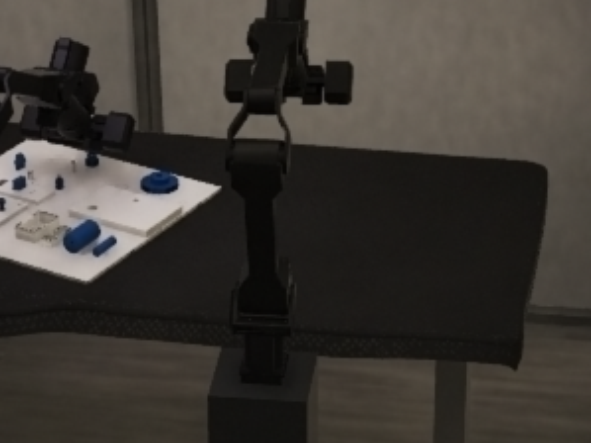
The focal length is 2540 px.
[request] what depth is point (186, 218) at
Measure in meters.
[reply] 4.04 m
[request] How far from the camera would you say point (34, 127) is in meters?
[reply] 4.11 m
[request] What's the distance from my viewpoint to point (530, 234) in meters?
[reply] 3.99 m
[request] What's the camera depth reading for point (153, 165) in meters?
[reply] 4.22 m
[request] what is distance of point (333, 311) to the camera
Measure in meters.
[reply] 3.76 m
[request] How far away from the viewer does point (431, 157) sit in meters?
[reply] 4.24 m
